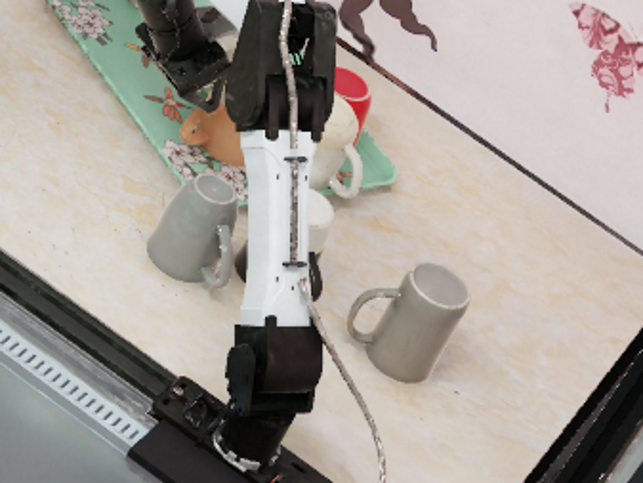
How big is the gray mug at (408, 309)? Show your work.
Actual size ≈ 13.2 cm
Endpoints: (375, 367), (435, 263)
Size in the image = √((435 - 375)² + (367 - 263)²) = 120 px
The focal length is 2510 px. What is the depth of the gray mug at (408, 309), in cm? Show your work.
Depth = focal length · actual size / size in the image = 2510 · 13.2 / 120 = 276.1 cm
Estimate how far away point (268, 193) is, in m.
2.474
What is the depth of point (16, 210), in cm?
270.9
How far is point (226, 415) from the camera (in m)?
2.556
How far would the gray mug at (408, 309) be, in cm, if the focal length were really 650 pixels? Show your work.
Depth = focal length · actual size / size in the image = 650 · 13.2 / 120 = 71.5 cm
